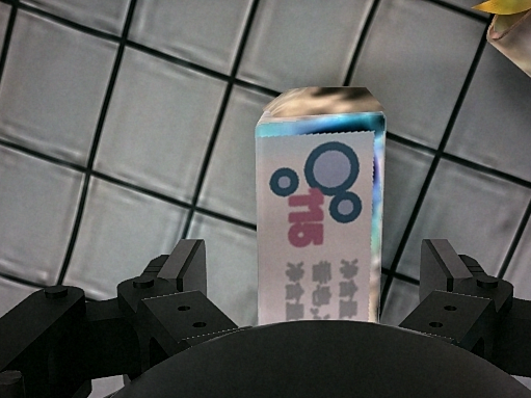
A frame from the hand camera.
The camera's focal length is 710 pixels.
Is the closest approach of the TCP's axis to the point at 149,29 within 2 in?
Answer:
no
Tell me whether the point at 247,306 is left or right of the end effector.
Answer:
left
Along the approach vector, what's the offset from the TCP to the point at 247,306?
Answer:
4.2 cm
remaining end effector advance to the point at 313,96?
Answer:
0.8 cm
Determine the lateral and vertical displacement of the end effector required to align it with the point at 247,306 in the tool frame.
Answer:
left by 2.3 cm and down by 2.8 cm
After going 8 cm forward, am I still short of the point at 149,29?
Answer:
no
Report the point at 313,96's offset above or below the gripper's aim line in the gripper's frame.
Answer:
up by 5.1 cm
